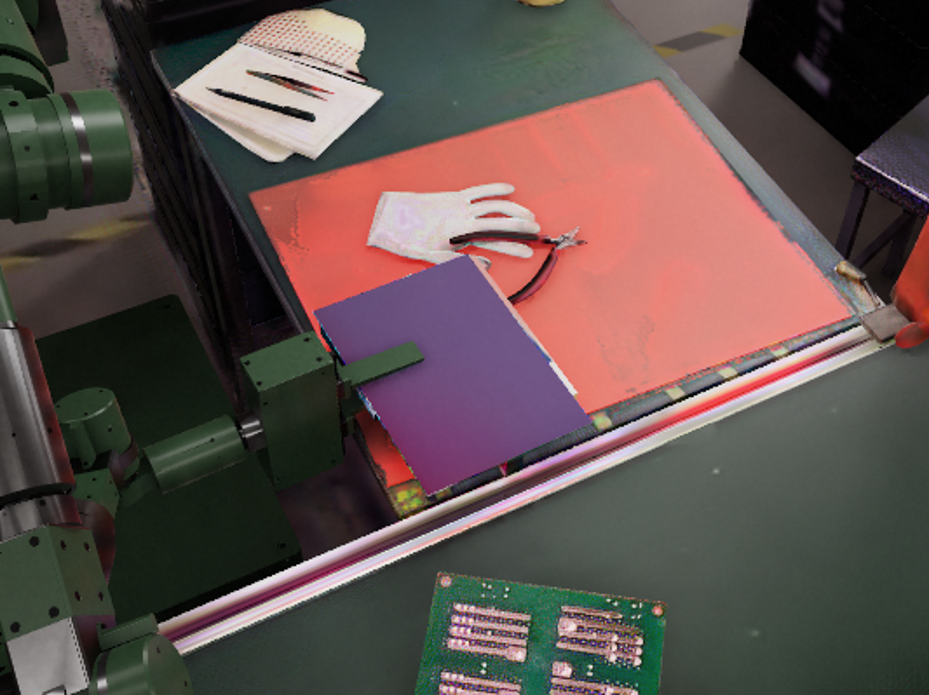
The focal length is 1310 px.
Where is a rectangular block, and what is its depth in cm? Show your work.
Position in the image: (436, 415)
Edge pixels: (373, 419), (524, 321)
Apparent size = √((524 − 373)² + (419 − 321)²) = 180 px
Real size ≈ 17.8 cm
Distance = focal length × real size / apparent size = 1310 × 17.8 / 180 = 129.5 cm
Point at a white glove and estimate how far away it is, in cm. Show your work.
Position in the image: (396, 220)
Edge pixels: (369, 231), (534, 218)
Apparent size = √((534 − 369)² + (231 − 218)²) = 166 px
Real size ≈ 18.0 cm
Distance = focal length × real size / apparent size = 1310 × 18.0 / 166 = 142.0 cm
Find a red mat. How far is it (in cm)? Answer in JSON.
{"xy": [609, 303], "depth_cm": 136.3}
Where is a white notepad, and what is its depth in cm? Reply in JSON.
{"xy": [264, 133], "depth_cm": 149.9}
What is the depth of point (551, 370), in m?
1.228
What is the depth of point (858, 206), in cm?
201.0
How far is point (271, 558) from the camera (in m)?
1.696
